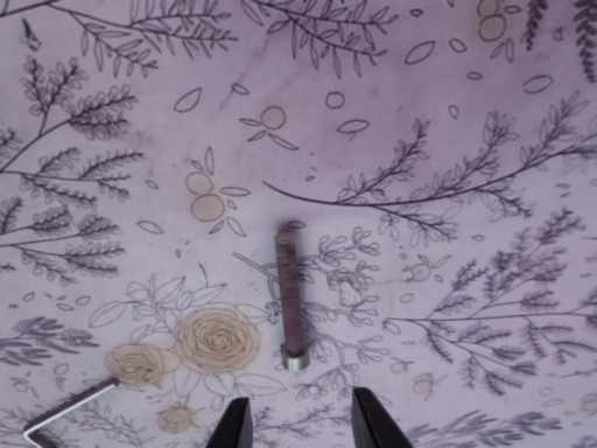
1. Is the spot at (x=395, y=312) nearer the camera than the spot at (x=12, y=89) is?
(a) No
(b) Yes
a
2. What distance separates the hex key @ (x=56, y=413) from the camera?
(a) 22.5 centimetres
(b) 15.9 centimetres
b
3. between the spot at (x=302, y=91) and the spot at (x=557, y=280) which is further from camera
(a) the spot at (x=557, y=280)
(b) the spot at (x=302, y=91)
a
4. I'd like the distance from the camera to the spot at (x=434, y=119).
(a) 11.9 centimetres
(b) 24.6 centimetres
a
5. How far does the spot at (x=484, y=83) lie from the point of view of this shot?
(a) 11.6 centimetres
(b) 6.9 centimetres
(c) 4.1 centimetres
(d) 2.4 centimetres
a
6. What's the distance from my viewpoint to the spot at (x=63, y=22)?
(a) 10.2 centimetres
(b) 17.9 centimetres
a
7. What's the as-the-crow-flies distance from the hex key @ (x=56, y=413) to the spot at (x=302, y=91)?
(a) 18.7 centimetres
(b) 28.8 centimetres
a
